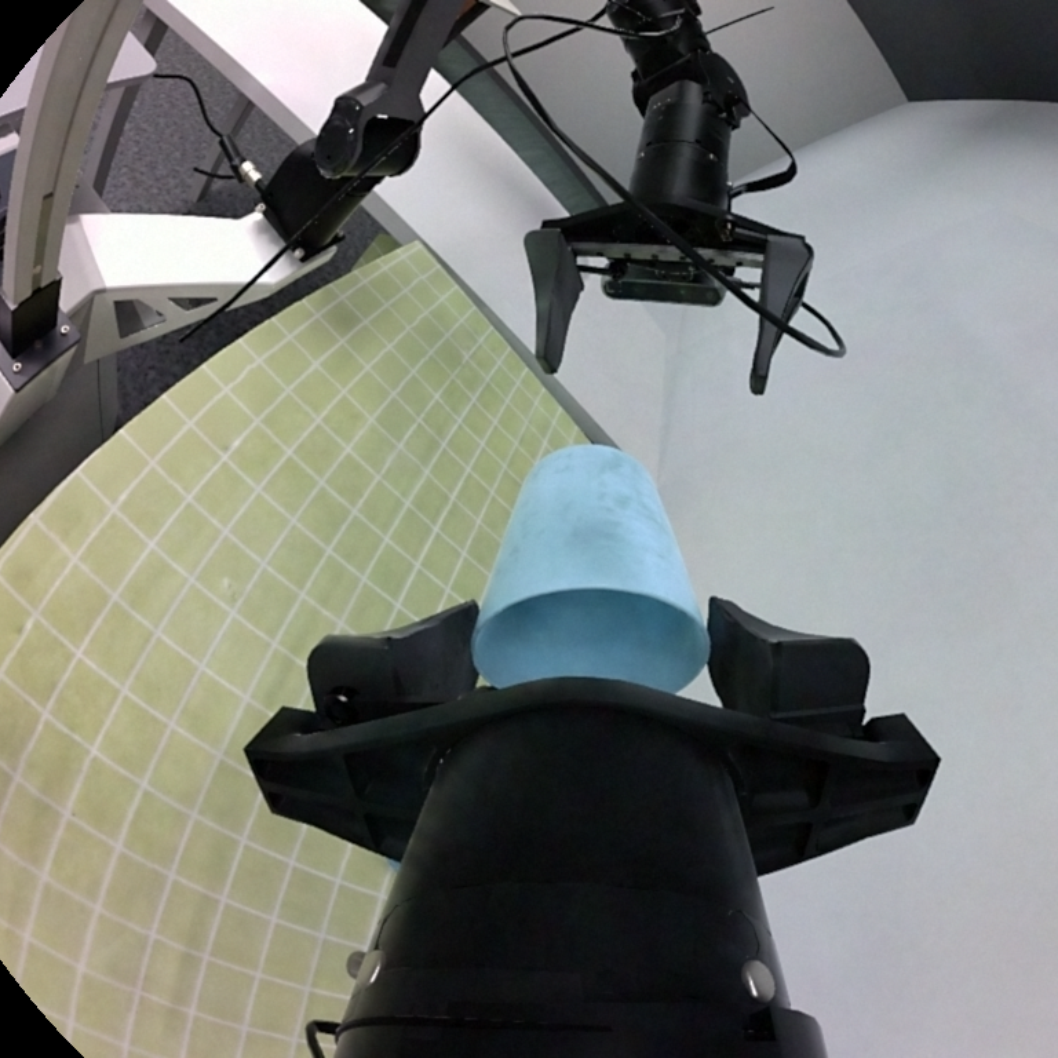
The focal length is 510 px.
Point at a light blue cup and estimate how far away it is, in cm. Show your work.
Pixel: (606, 518)
Endpoints: (494, 565), (687, 571)
Size in pixels = √((687 - 494)² + (571 - 565)²) = 193 px
True size ≈ 6.0 cm
Distance from the camera = focal length × true size / size in pixels = 510 × 6.0 / 193 = 15.9 cm
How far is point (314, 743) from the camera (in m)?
0.082
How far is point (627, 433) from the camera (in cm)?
90.9
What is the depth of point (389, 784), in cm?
8.6
